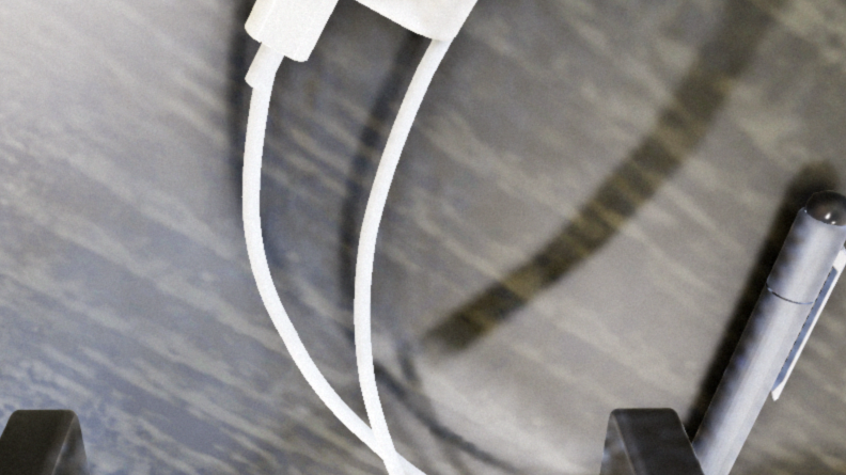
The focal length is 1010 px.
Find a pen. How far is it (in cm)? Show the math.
Location: (801, 250)
Edge pixels: (744, 329), (800, 355)
Span in pixels = sqrt((800 - 744)**2 + (355 - 329)**2) = 62 px
True span ~ 1.1 cm
Depth = focal length * true span / span in pixels = 1010 * 1.1 / 62 = 17.9 cm
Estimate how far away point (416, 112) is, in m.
0.16
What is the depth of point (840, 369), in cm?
19.5
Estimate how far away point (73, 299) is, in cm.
19.1
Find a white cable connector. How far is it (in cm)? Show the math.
Location: (298, 25)
Edge pixels: (249, 14), (314, 46)
Span in pixels = sqrt((314 - 249)**2 + (46 - 14)**2) = 72 px
True span ~ 1.0 cm
Depth = focal length * true span / span in pixels = 1010 * 1.0 / 72 = 14.0 cm
